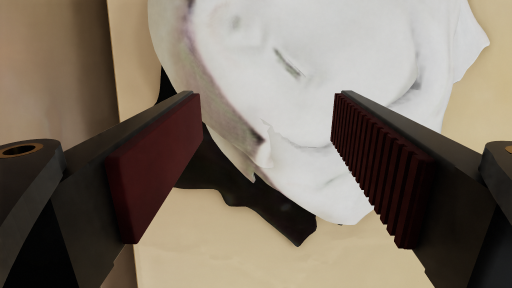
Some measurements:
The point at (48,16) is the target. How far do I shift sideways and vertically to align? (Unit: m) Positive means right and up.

-0.30, 0.06

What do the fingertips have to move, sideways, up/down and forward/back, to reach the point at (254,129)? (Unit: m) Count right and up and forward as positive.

-0.01, -0.03, 0.07

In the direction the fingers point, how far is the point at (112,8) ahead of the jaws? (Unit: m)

0.20

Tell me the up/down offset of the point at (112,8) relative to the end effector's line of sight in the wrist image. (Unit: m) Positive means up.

0.06

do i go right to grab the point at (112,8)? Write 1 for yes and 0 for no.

0

